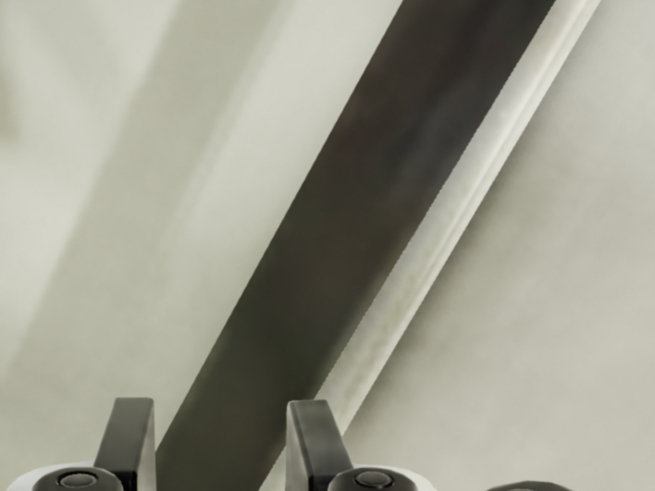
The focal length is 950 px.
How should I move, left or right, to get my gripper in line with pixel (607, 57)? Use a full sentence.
Compared with the jaws, pixel (607, 57) is off to the right.
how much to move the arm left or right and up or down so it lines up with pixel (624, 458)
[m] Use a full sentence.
The end effector points straight at pixel (624, 458) after shifting 0.113 meters to the right and 0.037 meters down.
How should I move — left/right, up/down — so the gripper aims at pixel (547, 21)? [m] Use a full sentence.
To face pixel (547, 21) head-on, the hand should translate 0.074 meters to the right and 0.076 meters up.
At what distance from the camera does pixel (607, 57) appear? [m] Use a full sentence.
Looking through the camera, pixel (607, 57) is about 0.236 meters away.
